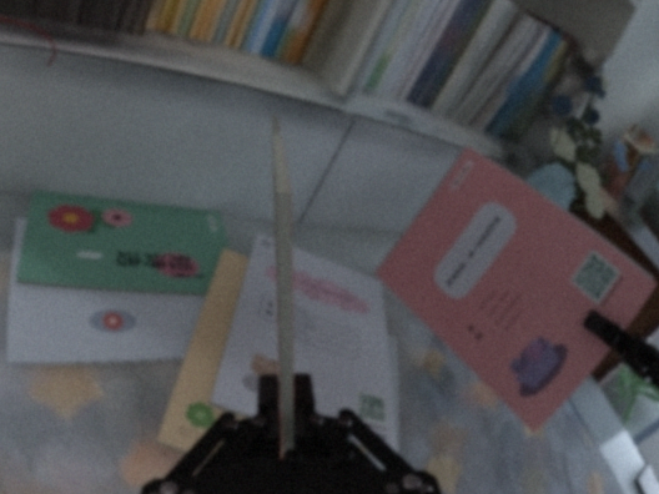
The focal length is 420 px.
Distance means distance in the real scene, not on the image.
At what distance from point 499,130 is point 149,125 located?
2.066 ft

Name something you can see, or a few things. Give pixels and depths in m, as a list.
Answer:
- green book [58,236]: 0.353 m
- books [282,15]: 0.434 m
- cabinet [202,126]: 0.414 m
- pink book [529,351]: 0.352 m
- flower bouquet [592,177]: 0.582 m

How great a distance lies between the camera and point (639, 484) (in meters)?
0.473

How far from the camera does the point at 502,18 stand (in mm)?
553

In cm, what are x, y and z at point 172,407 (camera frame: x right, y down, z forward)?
(-11.4, 12.4, 28.7)

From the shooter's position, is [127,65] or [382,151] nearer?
[127,65]

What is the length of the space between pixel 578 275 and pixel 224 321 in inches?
12.90

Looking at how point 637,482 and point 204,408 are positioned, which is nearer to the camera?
point 204,408

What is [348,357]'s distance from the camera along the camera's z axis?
0.409 meters

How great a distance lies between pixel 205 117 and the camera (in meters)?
0.408

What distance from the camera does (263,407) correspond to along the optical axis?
0.150 m

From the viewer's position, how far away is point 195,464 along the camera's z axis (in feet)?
0.394

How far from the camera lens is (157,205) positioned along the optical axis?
1.503 feet

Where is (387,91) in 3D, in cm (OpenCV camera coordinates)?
(8.8, -22.1, 57.5)

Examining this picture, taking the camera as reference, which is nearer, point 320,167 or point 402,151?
point 320,167

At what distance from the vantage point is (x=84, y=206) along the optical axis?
1.307 ft

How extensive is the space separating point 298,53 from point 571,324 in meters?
0.426

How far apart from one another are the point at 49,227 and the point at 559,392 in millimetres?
511
